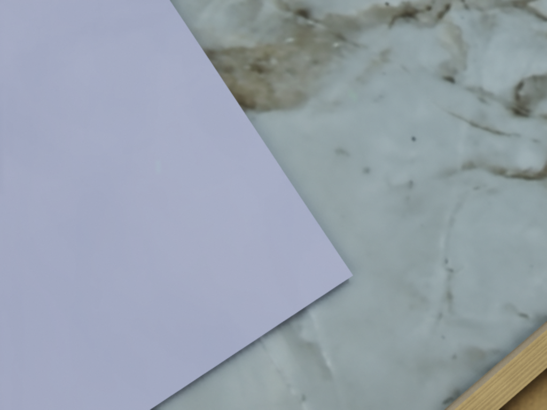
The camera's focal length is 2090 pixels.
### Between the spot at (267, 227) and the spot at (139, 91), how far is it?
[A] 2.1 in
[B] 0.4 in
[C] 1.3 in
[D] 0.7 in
A

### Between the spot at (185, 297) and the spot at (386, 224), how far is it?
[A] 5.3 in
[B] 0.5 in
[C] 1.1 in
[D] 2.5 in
D

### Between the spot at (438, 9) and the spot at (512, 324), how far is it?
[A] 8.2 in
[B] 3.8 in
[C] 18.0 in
B

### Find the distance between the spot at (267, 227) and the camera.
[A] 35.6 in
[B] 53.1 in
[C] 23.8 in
C

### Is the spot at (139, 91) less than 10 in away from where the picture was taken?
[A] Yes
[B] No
B

